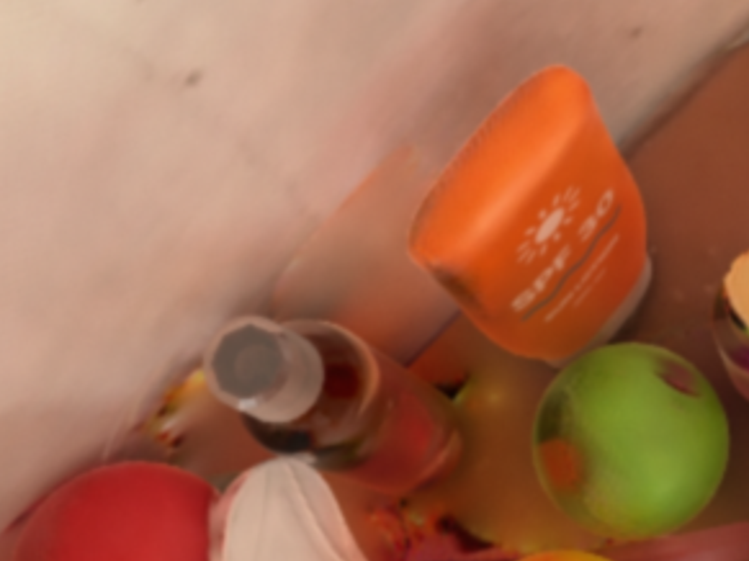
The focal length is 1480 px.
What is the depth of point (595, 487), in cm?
49.6
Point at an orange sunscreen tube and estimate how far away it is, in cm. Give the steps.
Location: (528, 253)
Opposite edges: (464, 311), (620, 155)
Apparent size = √((620 − 464)² + (311 − 155)²) = 221 px
Actual size ≈ 6.8 cm
Depth = focal length × actual size / apparent size = 1480 × 6.8 / 221 = 45.5 cm
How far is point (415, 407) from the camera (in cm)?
49.8
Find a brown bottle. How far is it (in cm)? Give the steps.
Location: (389, 449)
Opposite edges: (329, 473), (388, 358)
Apparent size = √((388 − 329)² + (473 − 358)²) = 129 px
Actual size ≈ 4.1 cm
Depth = focal length × actual size / apparent size = 1480 × 4.1 / 129 = 47.0 cm
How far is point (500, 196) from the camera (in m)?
0.40
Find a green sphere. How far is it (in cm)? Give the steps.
Location: (652, 461)
Opposite edges: (630, 342), (630, 539)
Apparent size = 539 − 342 = 197 px
Actual size ≈ 6.8 cm
Depth = focal length × actual size / apparent size = 1480 × 6.8 / 197 = 51.1 cm
